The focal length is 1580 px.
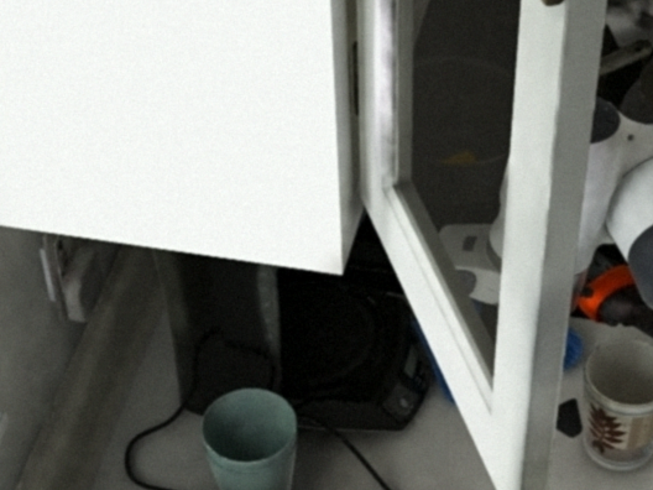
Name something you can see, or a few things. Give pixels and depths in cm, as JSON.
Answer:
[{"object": "open cabinet door", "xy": [450, 128], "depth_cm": 89.7}]

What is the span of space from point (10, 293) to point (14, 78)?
0.38 m

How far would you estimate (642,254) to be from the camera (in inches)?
47.82

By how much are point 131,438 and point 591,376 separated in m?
0.47

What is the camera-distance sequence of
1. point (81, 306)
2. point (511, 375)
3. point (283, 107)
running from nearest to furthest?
point (511, 375) < point (283, 107) < point (81, 306)

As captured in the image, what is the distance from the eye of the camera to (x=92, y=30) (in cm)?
102.4

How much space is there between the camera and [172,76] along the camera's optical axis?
1035 millimetres

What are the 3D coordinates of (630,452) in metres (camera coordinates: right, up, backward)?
(0.300, -0.205, -1.552)

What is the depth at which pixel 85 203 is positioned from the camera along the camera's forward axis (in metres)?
1.14

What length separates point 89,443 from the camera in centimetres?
161.9

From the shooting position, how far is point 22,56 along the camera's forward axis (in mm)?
1054

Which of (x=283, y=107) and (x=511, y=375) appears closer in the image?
(x=511, y=375)

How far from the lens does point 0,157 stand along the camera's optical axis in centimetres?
112.8

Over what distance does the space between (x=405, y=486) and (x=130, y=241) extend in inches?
20.95

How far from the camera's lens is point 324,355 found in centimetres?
163.5

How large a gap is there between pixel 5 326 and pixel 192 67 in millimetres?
466

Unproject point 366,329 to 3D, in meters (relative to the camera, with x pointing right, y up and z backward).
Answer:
(0.042, -0.089, -1.658)

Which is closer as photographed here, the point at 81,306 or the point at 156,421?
the point at 81,306
